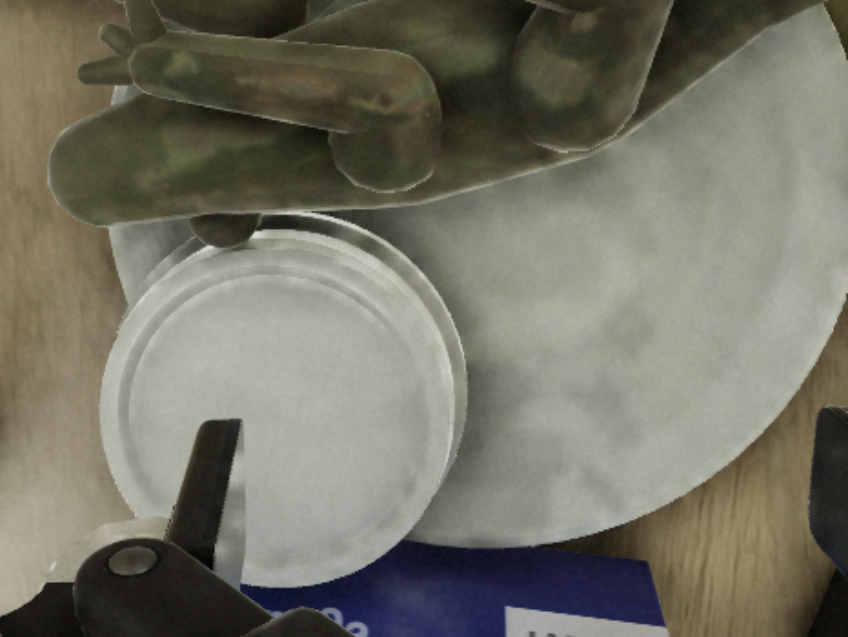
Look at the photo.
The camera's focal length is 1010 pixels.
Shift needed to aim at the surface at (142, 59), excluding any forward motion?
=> left 6.2 centimetres, then up 5.9 centimetres
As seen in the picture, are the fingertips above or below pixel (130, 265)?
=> below
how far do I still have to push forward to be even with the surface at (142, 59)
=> ~2.3 centimetres
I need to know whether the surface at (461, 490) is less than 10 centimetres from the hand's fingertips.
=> yes
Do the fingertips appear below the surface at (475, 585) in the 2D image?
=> no
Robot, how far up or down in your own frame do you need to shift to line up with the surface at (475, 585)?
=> down 6.6 centimetres
